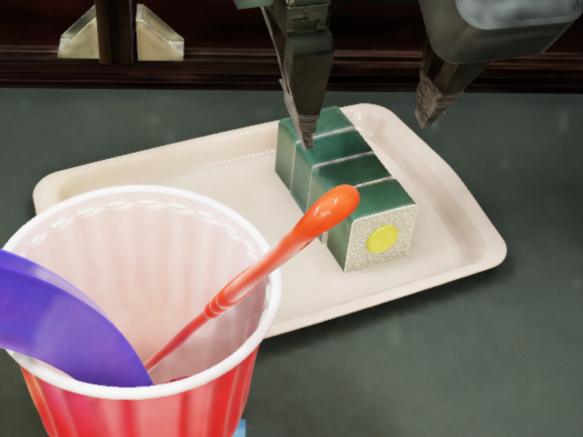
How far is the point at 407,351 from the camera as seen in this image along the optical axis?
0.456 metres

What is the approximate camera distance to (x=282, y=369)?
443 mm

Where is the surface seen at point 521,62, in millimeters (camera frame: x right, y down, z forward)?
(149, -101, 624)

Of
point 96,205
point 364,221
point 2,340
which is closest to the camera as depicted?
point 2,340

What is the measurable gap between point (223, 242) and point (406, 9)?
0.296m

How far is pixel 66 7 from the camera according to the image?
1.923 feet

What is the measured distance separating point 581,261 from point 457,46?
225mm

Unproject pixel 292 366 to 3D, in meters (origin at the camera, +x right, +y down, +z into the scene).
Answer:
(0.000, 0.069, 0.445)

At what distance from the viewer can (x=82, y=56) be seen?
1.920 feet

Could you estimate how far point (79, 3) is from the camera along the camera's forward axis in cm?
58.5

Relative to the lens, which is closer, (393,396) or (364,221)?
(393,396)

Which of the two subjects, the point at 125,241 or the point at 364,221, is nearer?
the point at 125,241

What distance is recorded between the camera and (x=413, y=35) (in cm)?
62.3

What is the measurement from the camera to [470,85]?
2.024 feet

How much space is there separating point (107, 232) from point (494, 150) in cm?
28.8

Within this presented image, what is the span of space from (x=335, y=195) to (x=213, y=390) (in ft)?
0.333

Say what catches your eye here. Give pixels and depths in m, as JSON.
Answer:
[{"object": "green sushi roll", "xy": [318, 156], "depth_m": 0.499}, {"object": "red utensil", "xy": [318, 220], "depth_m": 0.243}]

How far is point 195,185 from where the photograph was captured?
0.532m
